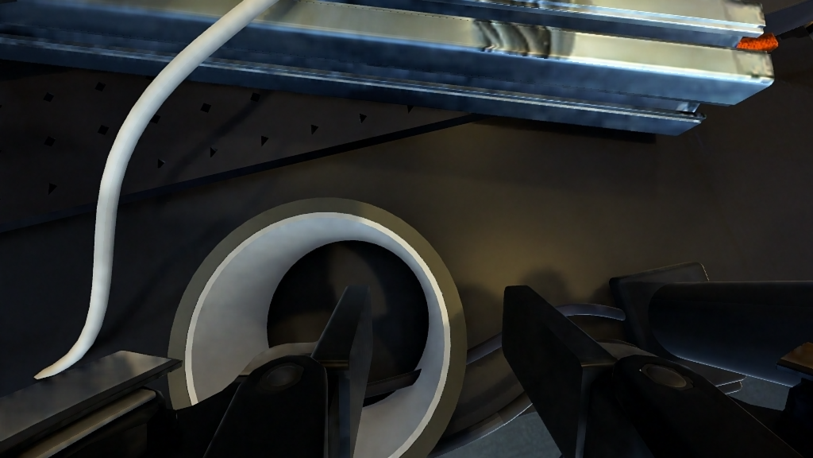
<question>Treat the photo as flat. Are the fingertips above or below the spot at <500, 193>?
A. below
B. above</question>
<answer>A.</answer>
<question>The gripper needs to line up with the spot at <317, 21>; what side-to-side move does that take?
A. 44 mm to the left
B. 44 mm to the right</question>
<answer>A.</answer>
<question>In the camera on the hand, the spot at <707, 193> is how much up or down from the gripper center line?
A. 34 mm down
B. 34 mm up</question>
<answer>B.</answer>
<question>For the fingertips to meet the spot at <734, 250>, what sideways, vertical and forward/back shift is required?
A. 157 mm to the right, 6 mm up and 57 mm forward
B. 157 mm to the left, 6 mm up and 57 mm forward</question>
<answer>A.</answer>
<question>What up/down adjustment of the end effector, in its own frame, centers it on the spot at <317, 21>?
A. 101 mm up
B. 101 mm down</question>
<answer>A.</answer>
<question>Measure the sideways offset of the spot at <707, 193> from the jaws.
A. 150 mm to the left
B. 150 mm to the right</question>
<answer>B.</answer>
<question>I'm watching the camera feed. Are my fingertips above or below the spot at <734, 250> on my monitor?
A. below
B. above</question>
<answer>A.</answer>
